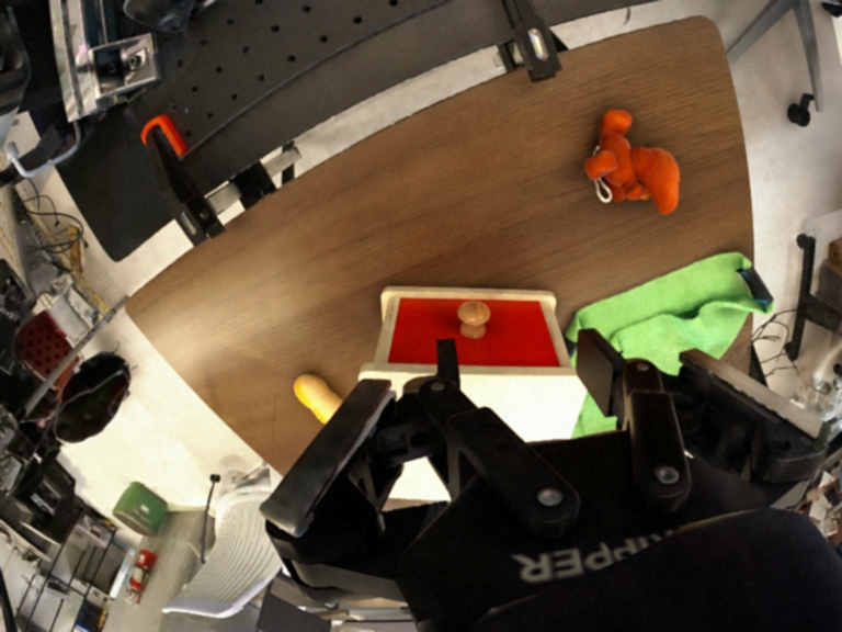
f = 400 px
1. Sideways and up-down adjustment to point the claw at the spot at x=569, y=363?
right: 58 millimetres, then down: 47 millimetres
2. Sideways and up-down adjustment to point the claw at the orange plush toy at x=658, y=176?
right: 118 millimetres, then up: 82 millimetres
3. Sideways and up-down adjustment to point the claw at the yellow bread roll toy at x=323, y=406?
left: 144 millimetres, then down: 152 millimetres
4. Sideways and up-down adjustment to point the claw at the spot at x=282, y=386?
left: 196 millimetres, then down: 144 millimetres
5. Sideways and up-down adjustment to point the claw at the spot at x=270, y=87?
left: 146 millimetres, then up: 138 millimetres
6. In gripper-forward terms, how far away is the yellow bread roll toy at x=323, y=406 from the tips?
~188 millimetres
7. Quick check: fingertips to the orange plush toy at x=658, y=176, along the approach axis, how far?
~98 millimetres
